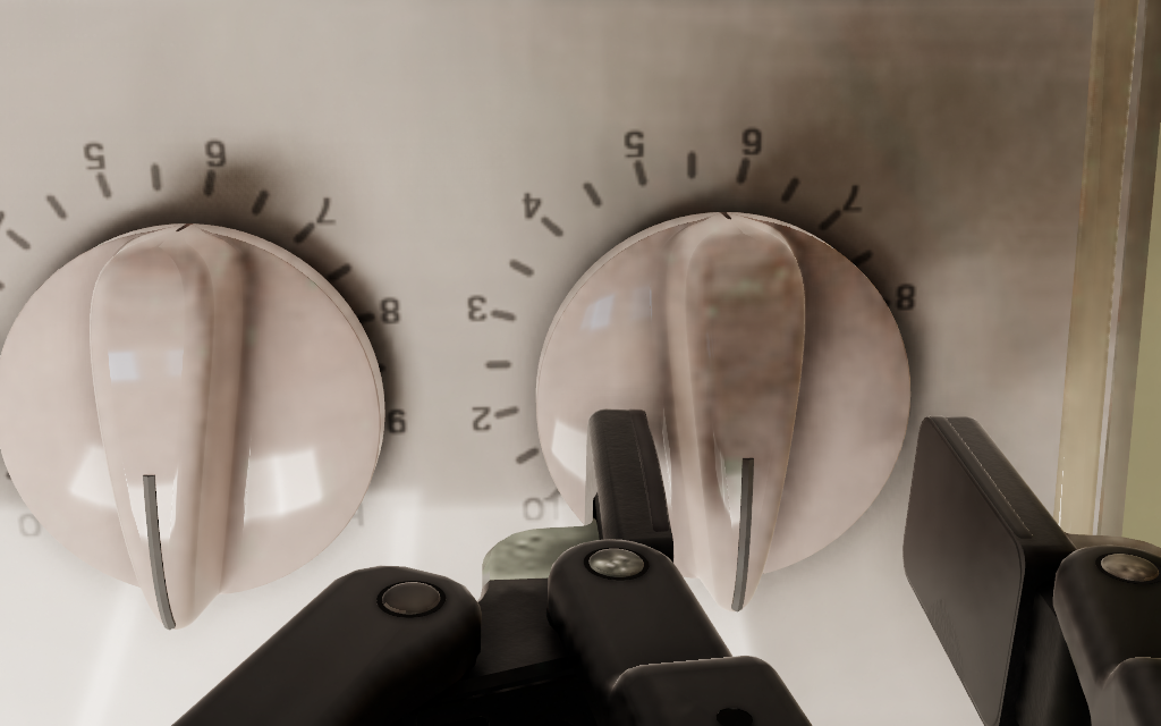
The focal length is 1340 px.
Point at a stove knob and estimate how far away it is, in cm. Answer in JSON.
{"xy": [744, 364], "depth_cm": 16.3}
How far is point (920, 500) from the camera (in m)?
0.164
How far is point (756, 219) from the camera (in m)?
0.178
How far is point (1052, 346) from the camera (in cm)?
19.1
